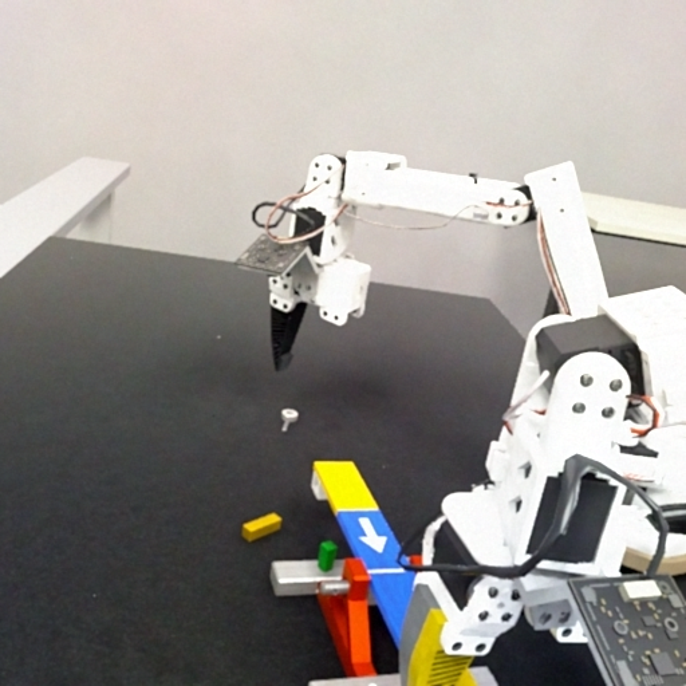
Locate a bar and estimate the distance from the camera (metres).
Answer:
(294, 584), 0.447 metres

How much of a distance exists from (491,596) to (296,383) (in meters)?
0.471

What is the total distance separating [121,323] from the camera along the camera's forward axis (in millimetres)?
808

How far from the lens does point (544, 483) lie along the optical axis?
0.260 m

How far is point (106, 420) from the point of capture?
609mm

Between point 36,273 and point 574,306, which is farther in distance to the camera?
point 36,273

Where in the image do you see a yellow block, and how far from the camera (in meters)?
[260,531], 0.495 meters

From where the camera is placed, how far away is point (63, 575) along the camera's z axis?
1.421 ft

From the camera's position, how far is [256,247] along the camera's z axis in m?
0.544

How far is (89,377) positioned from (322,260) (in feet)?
0.806

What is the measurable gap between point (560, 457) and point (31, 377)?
1.700ft

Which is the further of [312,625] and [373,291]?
[373,291]

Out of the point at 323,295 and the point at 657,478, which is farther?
the point at 323,295

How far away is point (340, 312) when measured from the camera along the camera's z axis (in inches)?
23.22

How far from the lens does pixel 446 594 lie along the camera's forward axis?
30.4cm

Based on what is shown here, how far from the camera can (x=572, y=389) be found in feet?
0.843

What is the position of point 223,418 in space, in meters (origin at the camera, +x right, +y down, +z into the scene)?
(-0.098, 0.062, 0.645)

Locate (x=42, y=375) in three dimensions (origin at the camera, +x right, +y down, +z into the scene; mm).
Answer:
(-253, 28, 662)

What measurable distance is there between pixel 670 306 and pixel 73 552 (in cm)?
34.9
